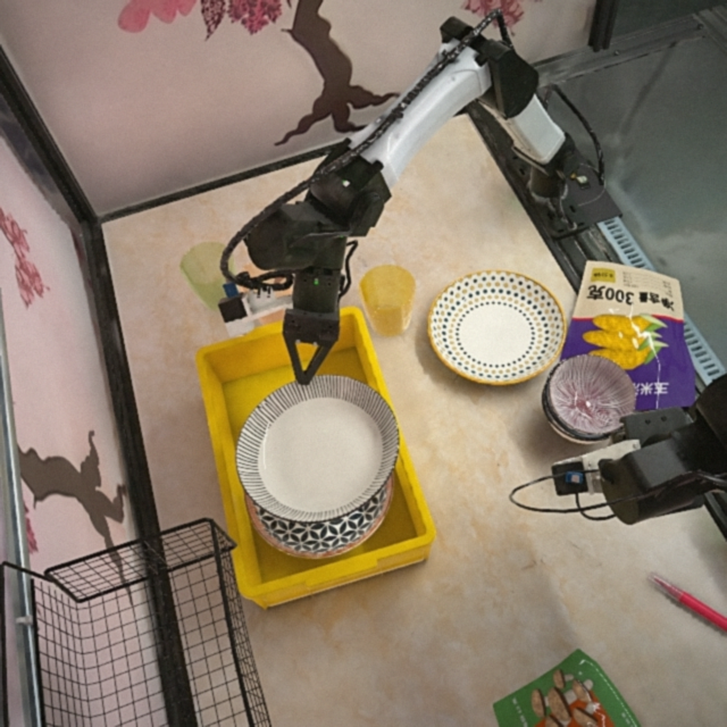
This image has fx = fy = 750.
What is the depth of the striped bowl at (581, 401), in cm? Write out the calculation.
True span ≈ 11.3 cm
Edge pixels: (548, 394), (635, 394)
Span in the image = 635 − 548 = 87 px
Distance = focal length × true span ÷ span in the image = 750 × 11.3 ÷ 87 = 97.4 cm
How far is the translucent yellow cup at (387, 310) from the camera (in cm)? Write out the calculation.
True span ≈ 11.1 cm
Edge pixels: (387, 264), (387, 337)
Span in the image = 337 − 264 = 73 px
Distance = focal length × true span ÷ span in the image = 750 × 11.1 ÷ 73 = 114.0 cm
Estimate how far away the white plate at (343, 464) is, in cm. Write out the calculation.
True span ≈ 20.2 cm
Edge pixels: (236, 470), (398, 429)
Span in the image = √((398 − 236)² + (470 − 429)²) = 167 px
Distance = focal length × true span ÷ span in the image = 750 × 20.2 ÷ 167 = 90.7 cm
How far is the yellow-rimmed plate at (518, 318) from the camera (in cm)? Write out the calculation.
True span ≈ 20.6 cm
Edge pixels: (427, 327), (566, 327)
Span in the image = 566 − 427 = 139 px
Distance = focal length × true span ÷ span in the image = 750 × 20.6 ÷ 139 = 111.2 cm
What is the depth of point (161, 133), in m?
1.311
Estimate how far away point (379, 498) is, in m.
0.997
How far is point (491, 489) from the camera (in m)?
1.020
